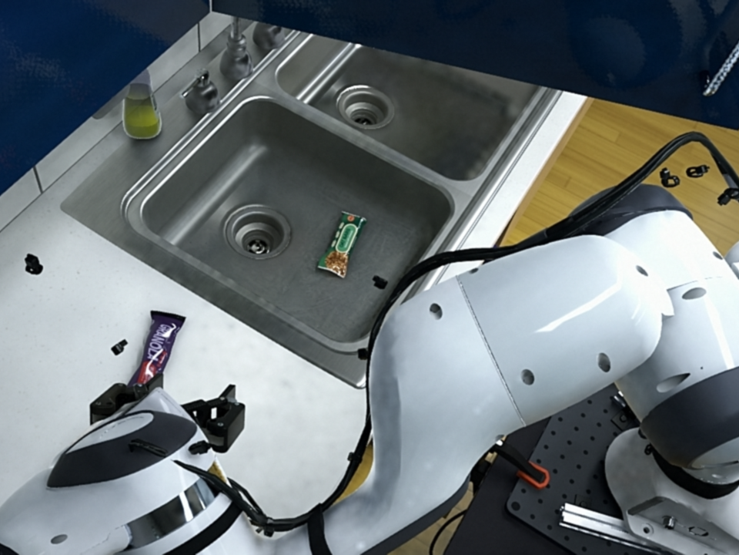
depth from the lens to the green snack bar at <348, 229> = 56.2 in
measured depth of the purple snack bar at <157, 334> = 44.3 in
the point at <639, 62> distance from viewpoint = 25.8 in
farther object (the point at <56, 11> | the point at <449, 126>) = The point at <449, 126>
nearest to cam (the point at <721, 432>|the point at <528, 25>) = The point at <721, 432>
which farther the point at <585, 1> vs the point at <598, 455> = The point at <598, 455>
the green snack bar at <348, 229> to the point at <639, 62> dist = 32.1 in
